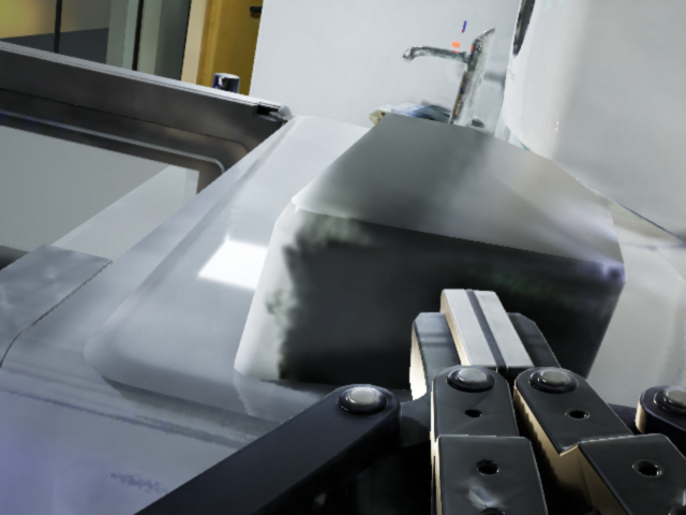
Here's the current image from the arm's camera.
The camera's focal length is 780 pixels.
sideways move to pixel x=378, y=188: 14 millimetres left
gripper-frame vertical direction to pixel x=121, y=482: down
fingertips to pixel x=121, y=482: 110 millimetres
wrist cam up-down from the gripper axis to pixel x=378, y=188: 11 millimetres up
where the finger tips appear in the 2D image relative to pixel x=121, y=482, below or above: above
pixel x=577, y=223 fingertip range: 106 millimetres
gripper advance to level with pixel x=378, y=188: 78 millimetres
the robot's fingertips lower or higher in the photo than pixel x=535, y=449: higher
